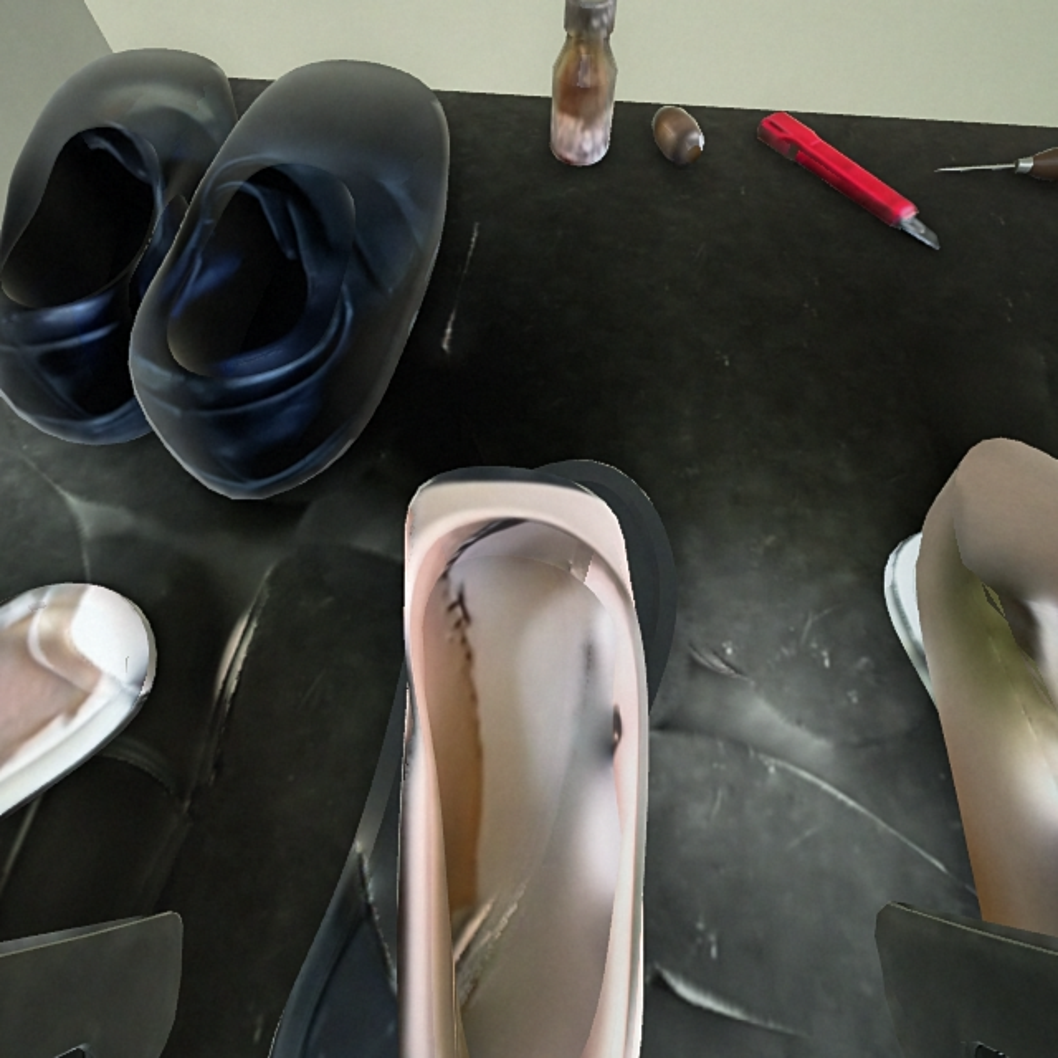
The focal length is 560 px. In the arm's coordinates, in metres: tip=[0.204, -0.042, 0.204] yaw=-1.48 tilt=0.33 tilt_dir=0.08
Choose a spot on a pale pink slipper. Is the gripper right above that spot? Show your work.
Pale pink slipper: pixel (566, 680)
Spot straight below the gripper: (527, 853)
Error right in the image ≈ 0.014 m
Error up in the image ≈ 0.052 m
Image right, in the arm's axes = (cos(yaw), sin(yaw)) = (cos(-1.48), sin(-1.48)) = (0.091, -0.996)
Image up, in the arm's axes = (-sin(yaw), cos(yaw)) = (0.996, 0.091)
Move = error right × image right + error up × image up = 0.014 × (0.091, -0.996) + 0.052 × (0.996, 0.091) = (0.053, -0.009) m
Target = tip + move = (0.204, -0.042) + (0.053, -0.009) = (0.257, -0.051) m
Length of the move = √(0.053² + (-0.009)²) = 0.054 m
Lined up (within 0.02 m)? 0.054 ≥ 0.02, so no
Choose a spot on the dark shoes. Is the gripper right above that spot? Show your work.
Dark shoes: pixel (235, 296)
Spot straight below the gripper: (527, 853)
Error right in the image ≈ -0.136 m
Error up in the image ≈ 0.225 m
Image right, in the arm's axes = (cos(yaw), sin(yaw)) = (cos(-1.48), sin(-1.48)) = (0.091, -0.996)
Image up, in the arm's axes = (-sin(yaw), cos(yaw)) = (0.996, 0.091)
Move = error right × image right + error up × image up = -0.136 × (0.091, -0.996) + 0.225 × (0.996, 0.091) = (0.212, 0.156) m
Target = tip + move = (0.204, -0.042) + (0.212, 0.156) = (0.416, 0.114) m
Length of the move = √(0.212² + 0.156²) = 0.263 m
Lined up (within 0.02 m)? 0.263 ≥ 0.02, so no
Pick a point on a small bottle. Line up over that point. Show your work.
Small bottle: pixel (574, 66)
Spot straight below the gripper: (527, 853)
Error right in the image ≈ 0.025 m
Error up in the image ≈ 0.373 m
Image right, in the arm's axes = (cos(yaw), sin(yaw)) = (cos(-1.48), sin(-1.48)) = (0.091, -0.996)
Image up, in the arm's axes = (-sin(yaw), cos(yaw)) = (0.996, 0.091)
Move = error right × image right + error up × image up = 0.025 × (0.091, -0.996) + 0.373 × (0.996, 0.091) = (0.374, 0.009) m
Target = tip + move = (0.204, -0.042) + (0.374, 0.009) = (0.578, -0.033) m
Length of the move = √(0.374² + 0.009²) = 0.374 m
Lined up to begin with (within 0.02 m)? 0.374 ≥ 0.02, so no
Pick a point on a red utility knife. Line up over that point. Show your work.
Red utility knife: pixel (840, 177)
Spot straight below the gripper: (527, 853)
Error right in the image ≈ 0.186 m
Error up in the image ≈ 0.348 m
Image right, in the arm's axes = (cos(yaw), sin(yaw)) = (cos(-1.48), sin(-1.48)) = (0.091, -0.996)
Image up, in the arm's axes = (-sin(yaw), cos(yaw)) = (0.996, 0.091)
Move = error right × image right + error up × image up = 0.186 × (0.091, -0.996) + 0.348 × (0.996, 0.091) = (0.364, -0.154) m
Target = tip + move = (0.204, -0.042) + (0.364, -0.154) = (0.568, -0.196) m
Length of the move = √(0.364² + (-0.154)²) = 0.395 m
Lined up to begin with (within 0.02 m)? 0.395 ≥ 0.02, so no
